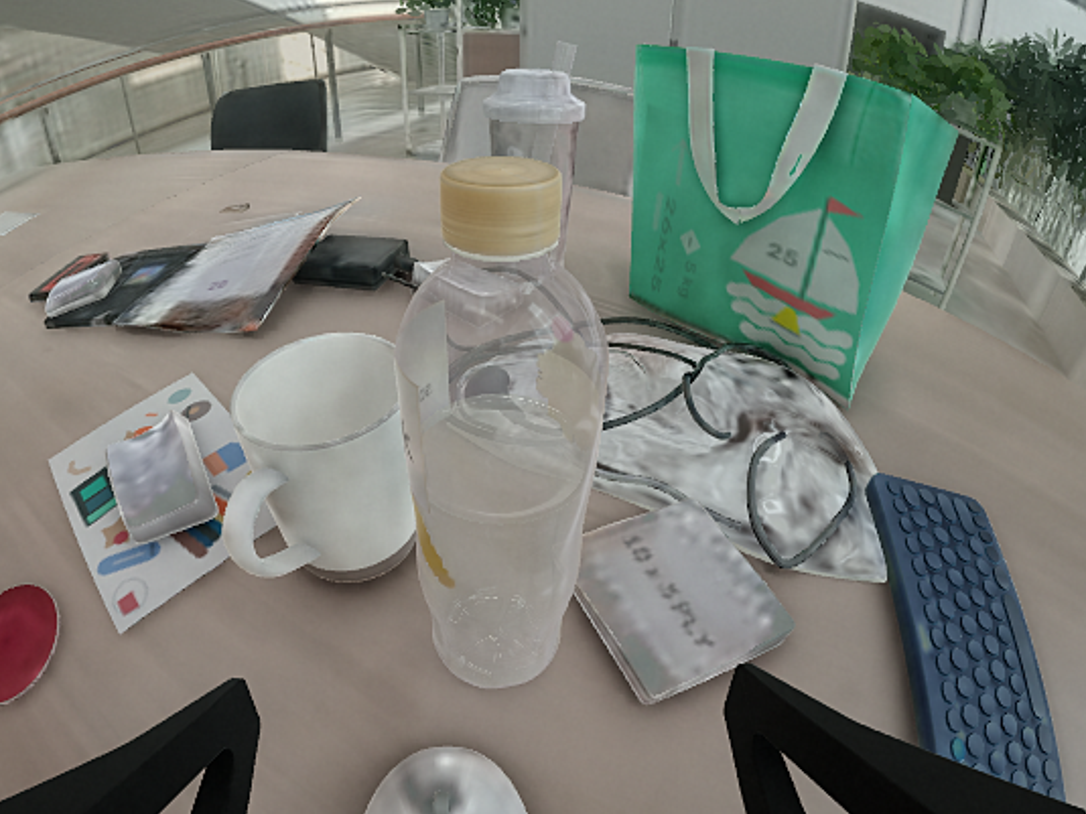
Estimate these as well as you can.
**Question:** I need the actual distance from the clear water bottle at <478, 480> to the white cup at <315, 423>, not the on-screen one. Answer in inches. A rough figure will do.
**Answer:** About 7 inches, straight-line.

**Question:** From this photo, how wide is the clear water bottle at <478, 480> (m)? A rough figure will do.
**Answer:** The clear water bottle at <478, 480>: about 0.06 meters.

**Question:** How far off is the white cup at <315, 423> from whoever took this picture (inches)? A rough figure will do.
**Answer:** It's 12 inches away.

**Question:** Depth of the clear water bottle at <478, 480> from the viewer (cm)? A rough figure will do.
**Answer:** I'd say 16 centimeters.

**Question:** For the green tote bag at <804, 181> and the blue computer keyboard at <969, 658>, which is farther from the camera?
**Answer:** The green tote bag is further.

